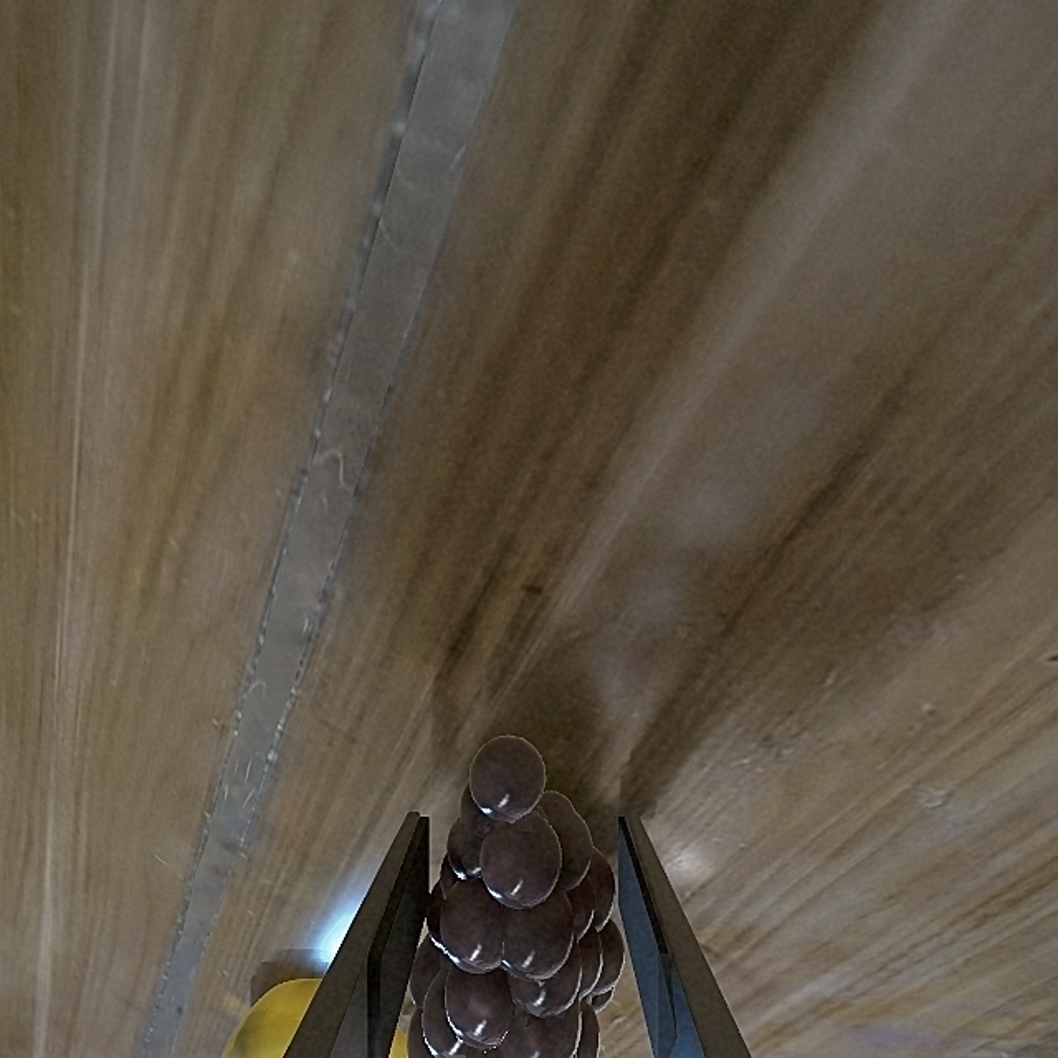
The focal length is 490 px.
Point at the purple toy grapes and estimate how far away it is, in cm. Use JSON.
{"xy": [529, 888], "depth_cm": 11.8}
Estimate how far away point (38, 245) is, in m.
0.150
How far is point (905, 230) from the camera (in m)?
0.099
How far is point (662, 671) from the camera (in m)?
0.147
